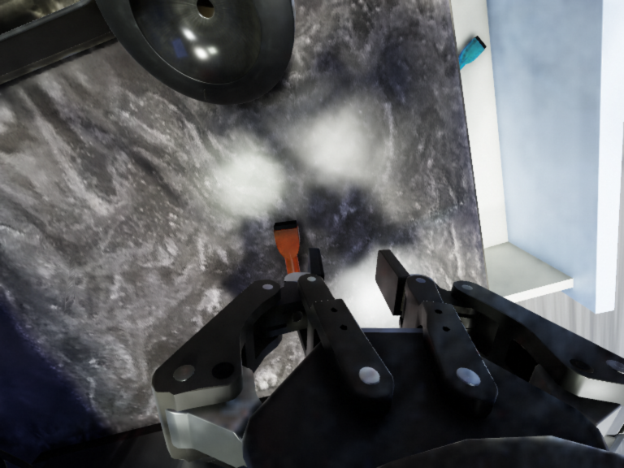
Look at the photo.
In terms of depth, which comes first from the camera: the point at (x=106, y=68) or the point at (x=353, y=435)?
The point at (x=353, y=435)
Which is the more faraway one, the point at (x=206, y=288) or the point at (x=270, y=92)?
The point at (x=206, y=288)
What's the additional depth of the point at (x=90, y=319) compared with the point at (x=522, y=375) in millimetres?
153 millimetres
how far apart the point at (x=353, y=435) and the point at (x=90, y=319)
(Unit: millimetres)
286 millimetres
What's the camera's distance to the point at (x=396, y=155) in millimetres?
202 millimetres
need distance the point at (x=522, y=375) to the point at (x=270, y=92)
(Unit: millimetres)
201 millimetres
